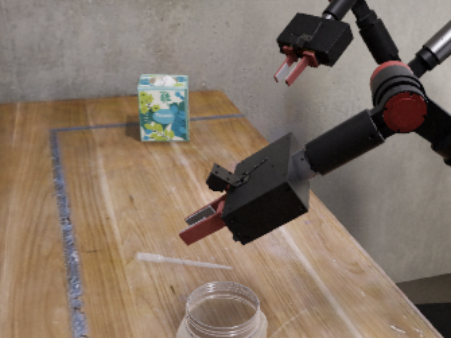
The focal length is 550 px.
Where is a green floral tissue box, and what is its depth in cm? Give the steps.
Location: (164, 124)
Edges: (138, 107), (188, 107)
Apparent span = 188 - 138 = 50 px
Real span ≈ 11.2 cm
Depth = focal length · real span / apparent span = 550 · 11.2 / 50 = 123.2 cm
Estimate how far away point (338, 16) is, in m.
1.196
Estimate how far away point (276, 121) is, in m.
1.772
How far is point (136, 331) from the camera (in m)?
0.736
